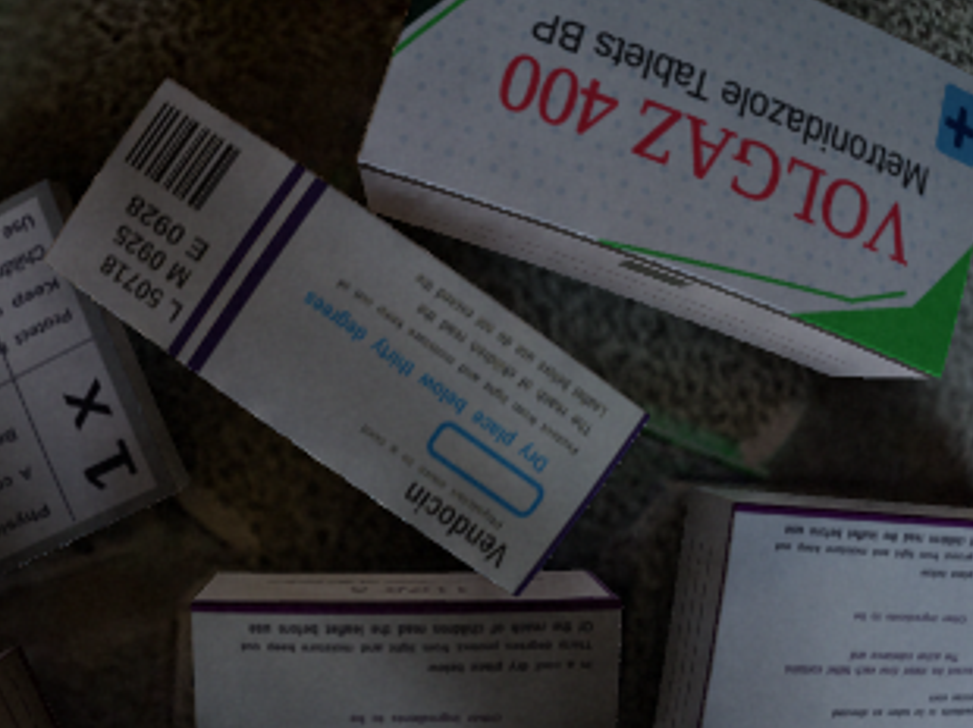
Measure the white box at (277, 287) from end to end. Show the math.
Actual size ~ 9.6 cm
Edges: (103, 163), (586, 508)
Size in pixels = sqrt((586 - 103)**2 + (508 - 163)**2) = 594 px
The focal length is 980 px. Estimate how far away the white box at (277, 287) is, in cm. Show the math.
Depth = focal length * actual size / size in pixels = 980 * 9.6 / 594 = 15.8 cm
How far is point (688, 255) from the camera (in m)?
0.15
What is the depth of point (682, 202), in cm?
14.6
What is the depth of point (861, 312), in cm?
14.6
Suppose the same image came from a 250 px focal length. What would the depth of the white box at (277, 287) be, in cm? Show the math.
Depth = focal length * actual size / size in pixels = 250 * 9.6 / 594 = 4.0 cm
